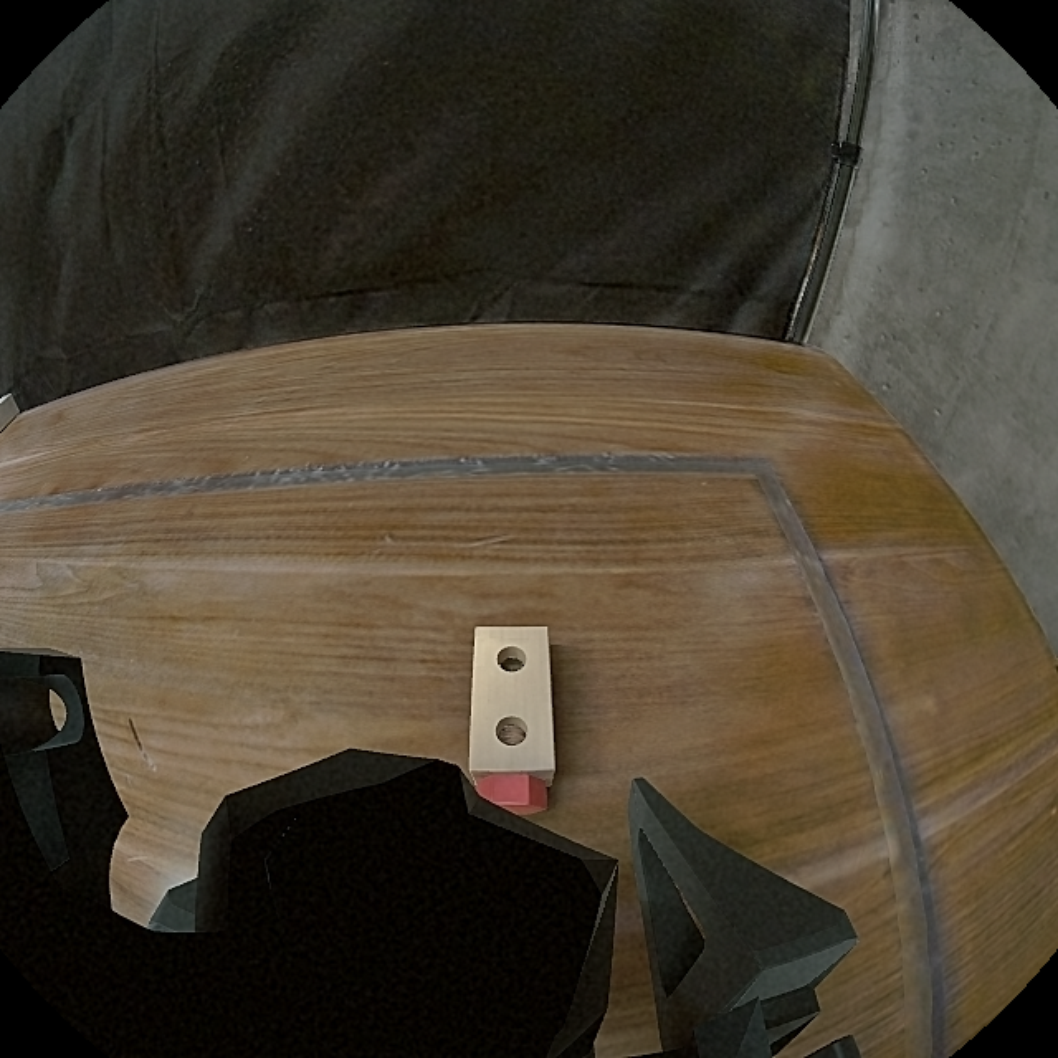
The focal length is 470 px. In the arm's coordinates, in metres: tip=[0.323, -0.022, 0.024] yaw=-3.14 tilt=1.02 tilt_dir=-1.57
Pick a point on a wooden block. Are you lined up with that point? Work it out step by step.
Wooden block: at (519, 691)
Spot straight below the gripper: (514, 821)
Offset right in the image ≈ 0.002 m
Offset up in the image ≈ 0.046 m
Image right, in the arm's axes = (cos(yaw), sin(yaw)) = (cos(-3.14), sin(-3.14)) = (-1.000, -0.002)
Image up, in the arm's axes = (-sin(yaw), cos(yaw)) = (0.002, -1.000)
Move = offset right × image right + offset up × image up = 0.002 × (-1.000, -0.002) + 0.046 × (0.002, -1.000) = (-0.002, -0.046) m
New position = tip + move = (0.323, -0.022) + (-0.002, -0.046) = (0.321, -0.068) m
Distance to move = √((-0.002)² + (-0.046)²) = 0.046 m
Lined up (within 0.02 m)? 0.046 ≥ 0.02, so no
